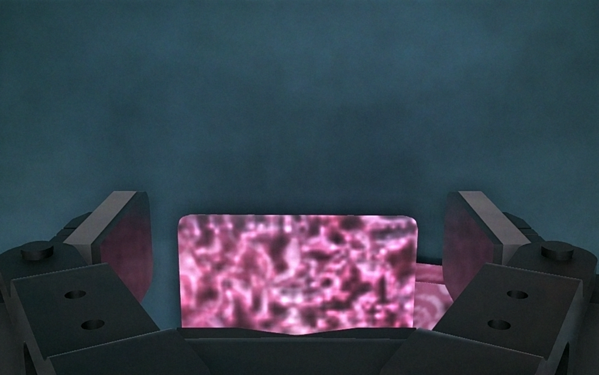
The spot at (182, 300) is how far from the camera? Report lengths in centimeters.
approximately 16.8 cm
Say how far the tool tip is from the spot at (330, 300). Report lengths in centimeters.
approximately 2.3 cm
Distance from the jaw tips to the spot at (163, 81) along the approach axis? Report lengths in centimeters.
approximately 1.6 cm
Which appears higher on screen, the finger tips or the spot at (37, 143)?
the spot at (37, 143)
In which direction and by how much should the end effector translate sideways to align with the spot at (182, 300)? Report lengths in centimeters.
left by 2.8 cm
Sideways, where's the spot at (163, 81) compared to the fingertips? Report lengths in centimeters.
left by 3.2 cm
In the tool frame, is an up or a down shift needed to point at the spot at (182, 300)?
down
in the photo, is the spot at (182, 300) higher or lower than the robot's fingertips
lower
